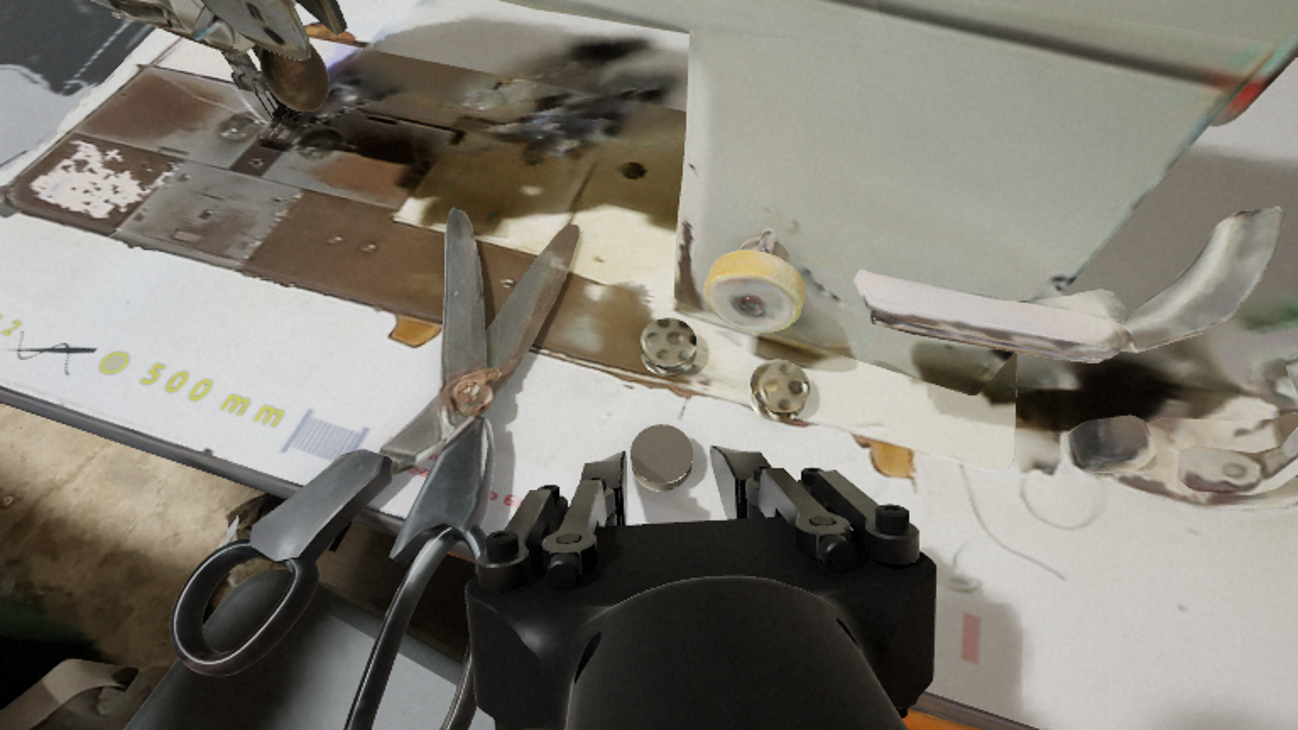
Quick check: width of the yellow rimmed wheel at pixel (751, 293) (mm)?
Answer:
I'd estimate 35 millimeters.
What's the distance from my viewpoint to the dark grey scissors (mm)?
Answer:
Estimated at 219 millimeters.
I want to know how far the shiny metal sewing attachment at pixel (1258, 467) is from the dark grey scissors at pixel (296, 539). [mm]
Answer:
Best guess: 341 millimeters.
Please estimate how far the yellow rimmed wheel at pixel (751, 293) lies from the sewing machine lever at pixel (1082, 332). [mm]
Answer:
Looks like 103 millimeters.
What distance separates the shiny metal sewing attachment from the camera (mm)?
Answer:
I'd estimate 213 millimeters.
